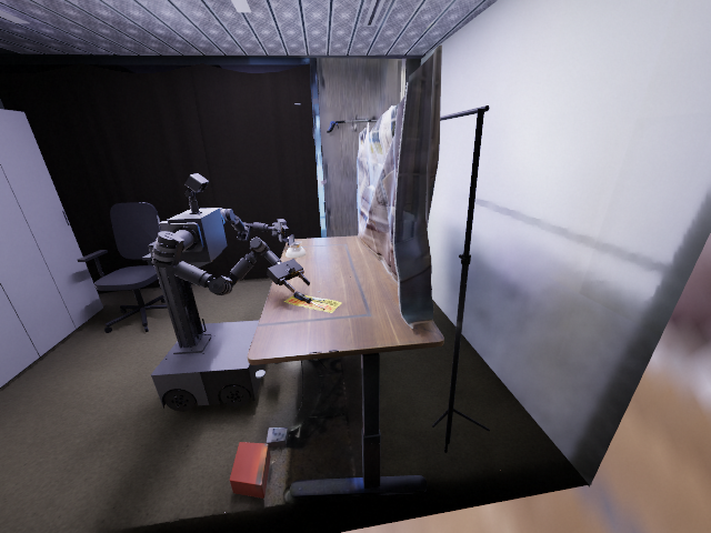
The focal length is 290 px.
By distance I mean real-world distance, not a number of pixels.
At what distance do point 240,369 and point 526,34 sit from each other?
8.464 ft

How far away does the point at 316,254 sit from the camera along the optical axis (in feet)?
6.724

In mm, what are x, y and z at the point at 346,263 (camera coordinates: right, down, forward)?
(-61, -18, 1879)

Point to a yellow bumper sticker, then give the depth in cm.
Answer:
[328, 307], 136.7 cm

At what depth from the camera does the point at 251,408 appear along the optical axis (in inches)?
75.30

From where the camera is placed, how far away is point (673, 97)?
1.030m

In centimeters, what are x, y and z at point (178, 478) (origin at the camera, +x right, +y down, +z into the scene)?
(-91.7, 109.5, 151.6)

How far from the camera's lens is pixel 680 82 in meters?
1.009

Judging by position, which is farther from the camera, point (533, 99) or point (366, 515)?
point (533, 99)

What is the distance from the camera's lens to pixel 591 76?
1317mm

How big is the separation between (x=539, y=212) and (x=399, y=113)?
41.55 inches

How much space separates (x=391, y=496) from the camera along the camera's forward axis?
1408 mm

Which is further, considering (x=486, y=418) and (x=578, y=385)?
(x=486, y=418)

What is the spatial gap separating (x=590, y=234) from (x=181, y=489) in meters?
2.334

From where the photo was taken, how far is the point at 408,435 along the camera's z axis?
1.701 metres

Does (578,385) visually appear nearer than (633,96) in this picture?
No

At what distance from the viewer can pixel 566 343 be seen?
1524 millimetres

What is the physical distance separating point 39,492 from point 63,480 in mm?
91
